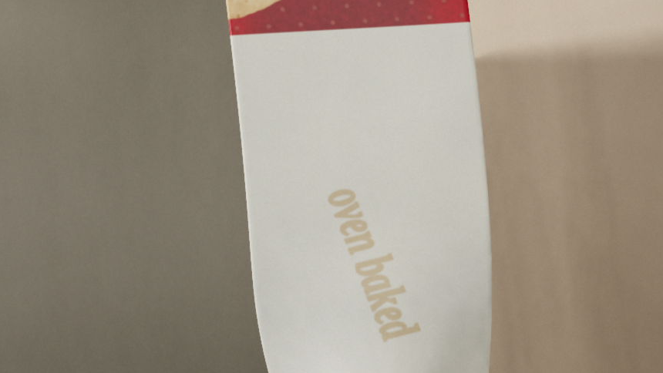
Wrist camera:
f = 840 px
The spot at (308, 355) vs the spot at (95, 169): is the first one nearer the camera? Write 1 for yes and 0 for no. 1
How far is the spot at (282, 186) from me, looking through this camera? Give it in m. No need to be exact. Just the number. 0.14
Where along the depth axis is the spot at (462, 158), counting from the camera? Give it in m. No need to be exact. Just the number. 0.14
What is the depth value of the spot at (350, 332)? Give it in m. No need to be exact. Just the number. 0.13
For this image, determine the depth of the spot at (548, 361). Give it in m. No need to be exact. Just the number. 0.21
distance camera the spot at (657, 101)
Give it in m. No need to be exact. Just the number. 0.19
